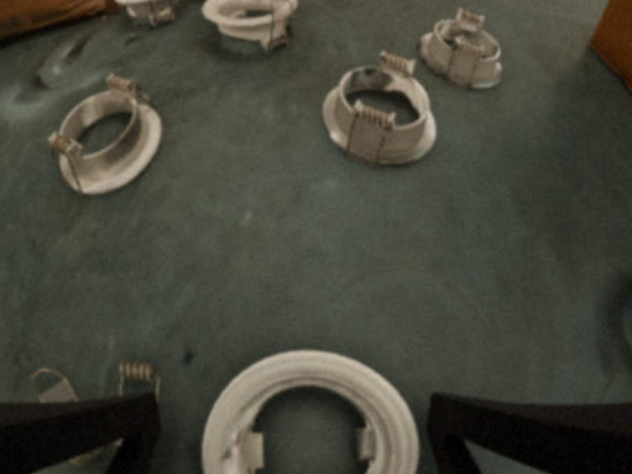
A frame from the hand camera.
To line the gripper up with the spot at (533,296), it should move 0.10 m to the right and 0.02 m up.
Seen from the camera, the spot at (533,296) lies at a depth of 0.14 m.
